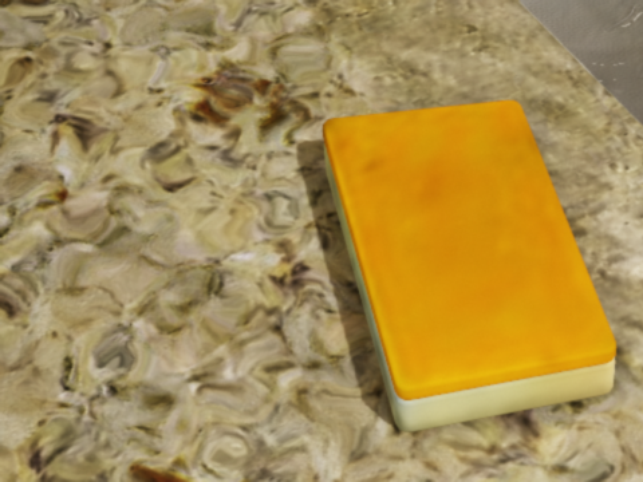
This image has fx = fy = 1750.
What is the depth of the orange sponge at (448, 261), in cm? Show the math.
True size ≈ 7.1 cm
Endpoints: (357, 286), (570, 228)
Size in the image = sqrt((570 - 357)^2 + (286 - 228)^2) = 221 px
Depth = focal length * true size / size in the image = 1750 * 7.1 / 221 = 56.2 cm
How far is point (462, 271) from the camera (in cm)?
54.9
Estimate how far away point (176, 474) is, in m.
0.526
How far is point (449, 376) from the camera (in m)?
0.523
